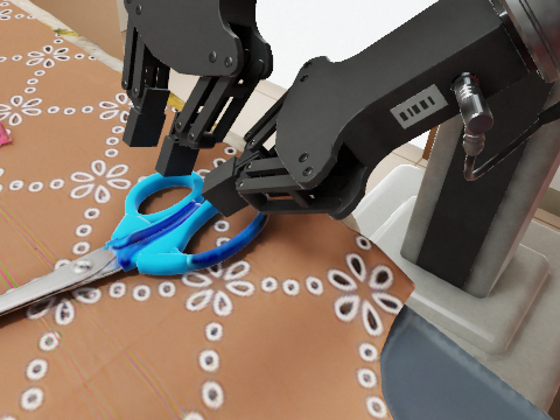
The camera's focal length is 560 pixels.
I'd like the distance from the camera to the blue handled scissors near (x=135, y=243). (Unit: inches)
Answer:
10.5 inches.
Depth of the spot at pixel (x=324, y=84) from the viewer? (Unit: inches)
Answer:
9.6 inches.
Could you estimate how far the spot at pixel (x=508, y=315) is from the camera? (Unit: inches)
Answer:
38.5 inches.
